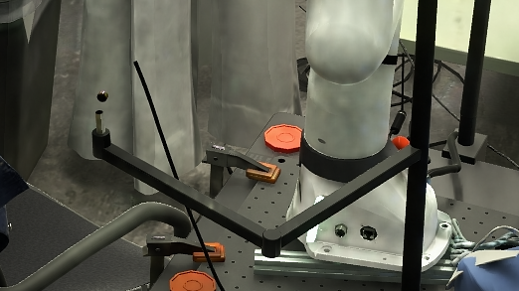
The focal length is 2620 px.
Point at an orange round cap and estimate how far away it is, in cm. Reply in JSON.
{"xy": [186, 283], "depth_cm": 347.9}
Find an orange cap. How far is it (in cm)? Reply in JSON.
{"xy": [274, 138], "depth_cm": 378.9}
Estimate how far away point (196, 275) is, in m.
3.49
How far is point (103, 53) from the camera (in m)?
4.74
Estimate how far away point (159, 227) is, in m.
4.88
